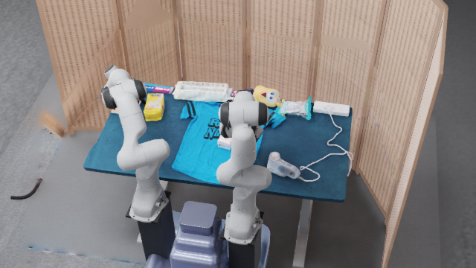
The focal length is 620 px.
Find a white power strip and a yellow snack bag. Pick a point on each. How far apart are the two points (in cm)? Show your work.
White power strip: pixel (317, 104), depth ~ 364.2 cm
Yellow snack bag: pixel (154, 100), depth ~ 362.8 cm
Offset across the image ~ 95.5 cm
Depth offset = 364.2 - 362.8 = 1.4 cm
Total distance = sqrt(offset across the image**2 + depth offset**2) = sqrt(95.5**2 + 1.4**2) = 95.5 cm
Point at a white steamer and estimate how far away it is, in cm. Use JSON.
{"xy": [275, 166], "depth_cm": 328.4}
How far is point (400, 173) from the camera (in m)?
3.651
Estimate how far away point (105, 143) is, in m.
3.492
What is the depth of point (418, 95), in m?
3.236
